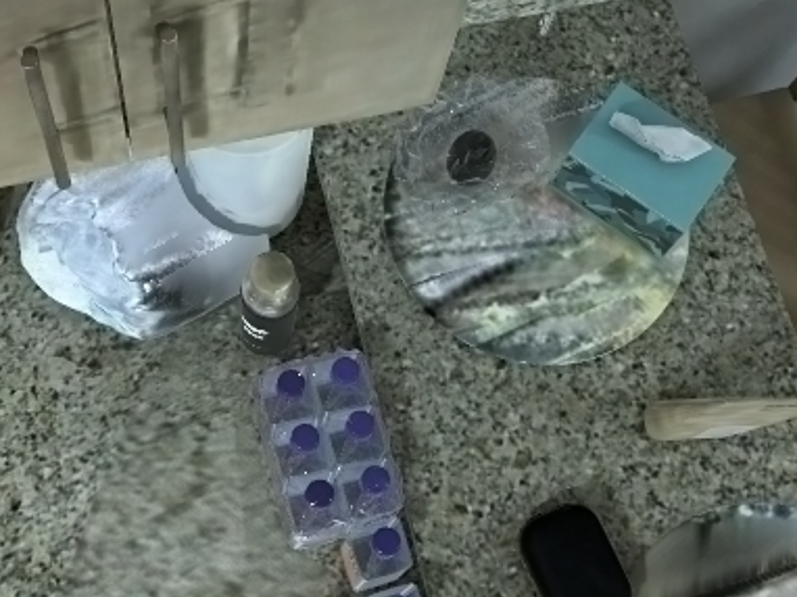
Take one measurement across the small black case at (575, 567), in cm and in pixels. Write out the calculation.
True size ~ 9.5 cm
Opposite edges: (534, 588), (612, 549)
Size in the image = sqrt((612 - 534)**2 + (588 - 549)**2) = 87 px
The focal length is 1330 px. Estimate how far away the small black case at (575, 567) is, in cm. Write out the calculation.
Distance = focal length * true size / size in the image = 1330 * 9.5 / 87 = 145.2 cm
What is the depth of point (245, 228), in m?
1.654
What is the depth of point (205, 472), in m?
1.609
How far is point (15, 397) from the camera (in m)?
1.625
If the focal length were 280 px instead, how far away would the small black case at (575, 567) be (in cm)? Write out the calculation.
Distance = focal length * true size / size in the image = 280 * 9.5 / 87 = 30.6 cm
